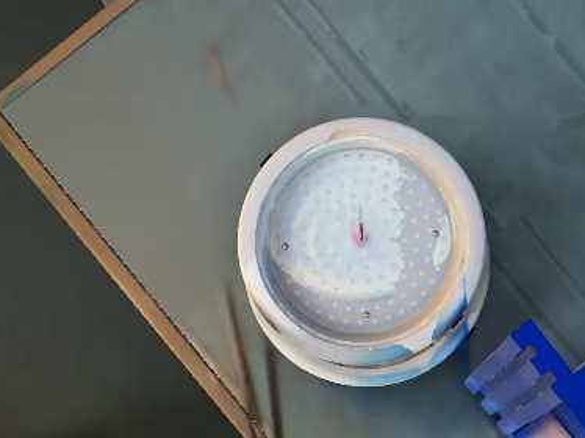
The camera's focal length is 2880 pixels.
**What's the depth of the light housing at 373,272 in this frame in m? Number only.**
2.09

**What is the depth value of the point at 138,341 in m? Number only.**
2.95

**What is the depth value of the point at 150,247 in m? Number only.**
2.13

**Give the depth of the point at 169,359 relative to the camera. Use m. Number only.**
2.95

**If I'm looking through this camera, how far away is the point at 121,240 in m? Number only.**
2.13

